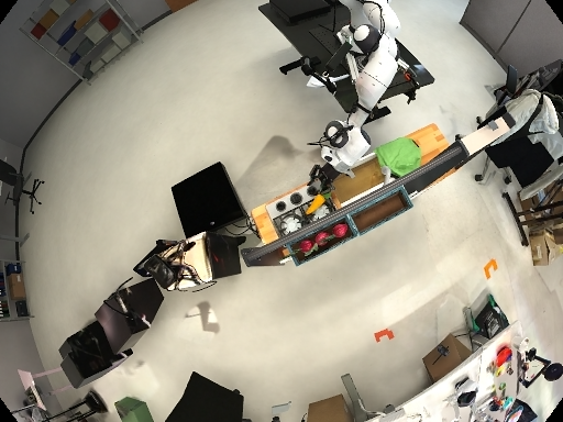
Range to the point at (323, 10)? 109cm.
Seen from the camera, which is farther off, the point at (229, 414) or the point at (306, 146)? The point at (306, 146).
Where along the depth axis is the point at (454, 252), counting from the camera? 140cm.
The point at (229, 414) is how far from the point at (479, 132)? 200cm.
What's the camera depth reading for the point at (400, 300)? 141cm.
